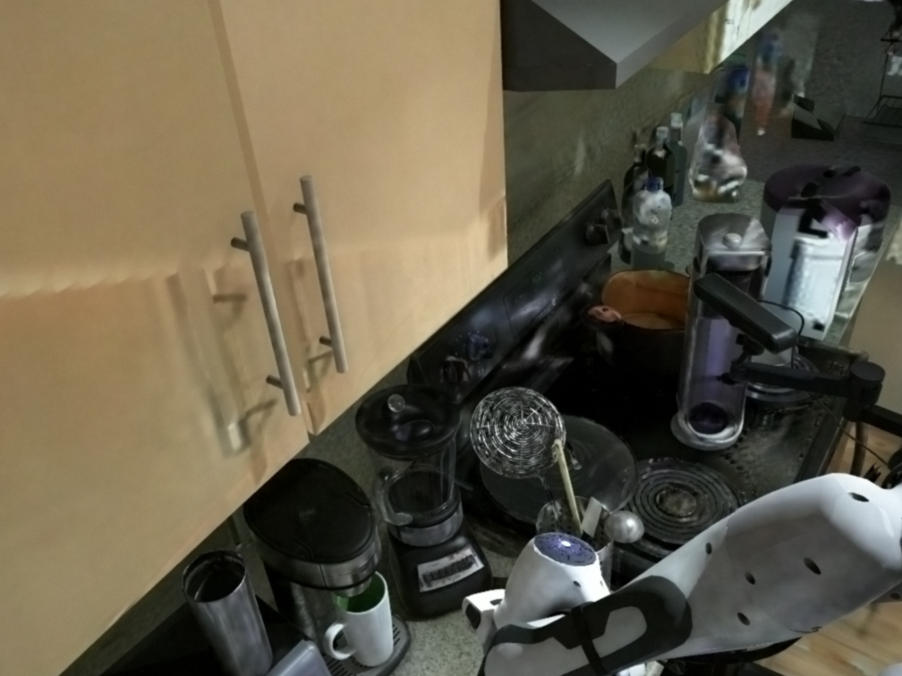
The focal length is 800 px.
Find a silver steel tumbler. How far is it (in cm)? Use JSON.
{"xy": [236, 620], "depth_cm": 97.4}
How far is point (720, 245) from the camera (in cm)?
132.5
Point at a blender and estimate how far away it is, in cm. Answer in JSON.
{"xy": [415, 570], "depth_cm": 132.8}
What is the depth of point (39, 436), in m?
0.59
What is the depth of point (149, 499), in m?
0.70
